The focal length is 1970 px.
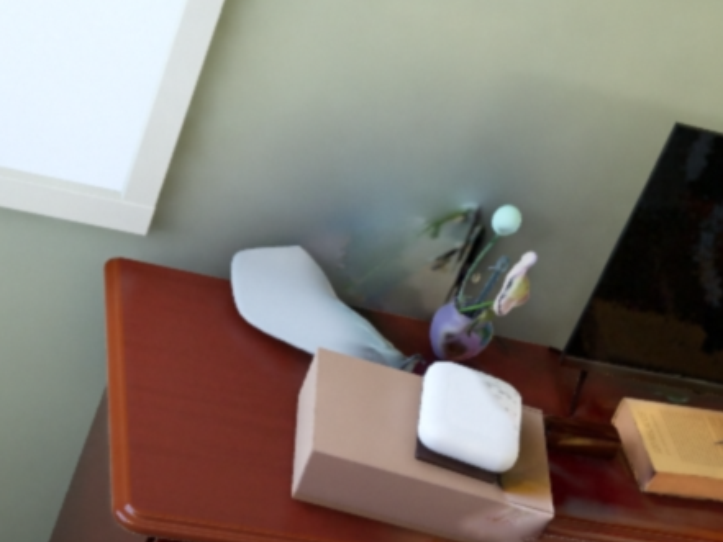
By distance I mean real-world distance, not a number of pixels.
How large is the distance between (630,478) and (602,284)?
28.5 cm

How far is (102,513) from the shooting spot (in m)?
2.812

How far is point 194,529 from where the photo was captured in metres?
2.464

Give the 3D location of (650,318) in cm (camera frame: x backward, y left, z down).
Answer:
(-289.3, -42.6, 7.0)

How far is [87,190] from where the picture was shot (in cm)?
281.6

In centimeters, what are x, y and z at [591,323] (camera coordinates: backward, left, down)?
(-288.3, -33.7, 7.7)

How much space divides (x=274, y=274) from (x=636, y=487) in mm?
607

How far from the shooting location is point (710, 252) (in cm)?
283.7

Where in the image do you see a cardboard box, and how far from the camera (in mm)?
(374,460), 2532 mm

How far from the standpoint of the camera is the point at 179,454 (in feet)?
8.387

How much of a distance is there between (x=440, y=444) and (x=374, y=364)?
0.624ft

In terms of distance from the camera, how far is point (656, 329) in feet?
9.542

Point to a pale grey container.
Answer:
(291, 313)

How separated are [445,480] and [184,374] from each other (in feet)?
1.310

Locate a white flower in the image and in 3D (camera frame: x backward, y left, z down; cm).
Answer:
(517, 287), at (-278.4, -22.0, 2.3)

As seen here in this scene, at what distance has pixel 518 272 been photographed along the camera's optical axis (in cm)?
276.7

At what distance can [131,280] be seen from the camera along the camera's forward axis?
2.825 m

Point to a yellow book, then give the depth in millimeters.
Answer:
(658,465), 2804 millimeters
